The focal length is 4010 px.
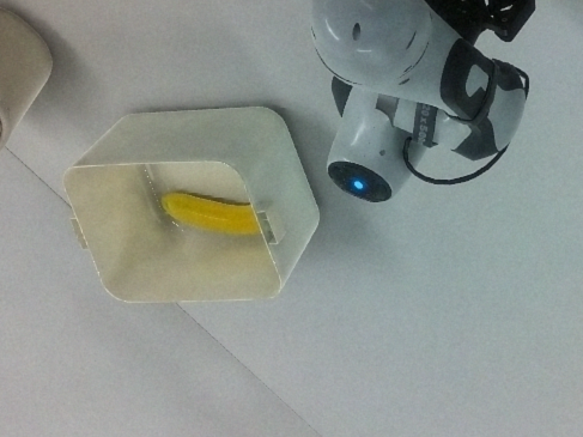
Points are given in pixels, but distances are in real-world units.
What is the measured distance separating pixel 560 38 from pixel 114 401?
2.969ft

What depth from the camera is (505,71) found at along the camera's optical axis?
392.8 centimetres

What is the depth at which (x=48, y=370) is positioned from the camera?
4945 millimetres

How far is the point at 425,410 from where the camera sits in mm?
4711

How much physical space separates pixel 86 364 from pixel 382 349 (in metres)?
0.423

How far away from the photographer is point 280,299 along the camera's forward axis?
4.706m

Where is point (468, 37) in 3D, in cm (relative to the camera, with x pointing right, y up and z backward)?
(18.1, 18.5, -410.7)

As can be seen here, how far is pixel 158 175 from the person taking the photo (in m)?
4.670

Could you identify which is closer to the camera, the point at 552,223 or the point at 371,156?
the point at 371,156

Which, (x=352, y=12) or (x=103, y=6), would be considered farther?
(x=103, y=6)

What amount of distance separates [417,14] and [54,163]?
1158 mm

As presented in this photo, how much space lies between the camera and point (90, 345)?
4.887 metres

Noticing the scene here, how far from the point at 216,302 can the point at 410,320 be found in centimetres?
25.5

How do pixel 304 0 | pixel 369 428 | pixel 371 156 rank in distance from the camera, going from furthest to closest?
1. pixel 369 428
2. pixel 304 0
3. pixel 371 156

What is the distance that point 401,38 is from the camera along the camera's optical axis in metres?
3.633

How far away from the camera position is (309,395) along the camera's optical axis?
188.11 inches

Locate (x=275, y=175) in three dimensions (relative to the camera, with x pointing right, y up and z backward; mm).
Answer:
(-17, 48, -4497)
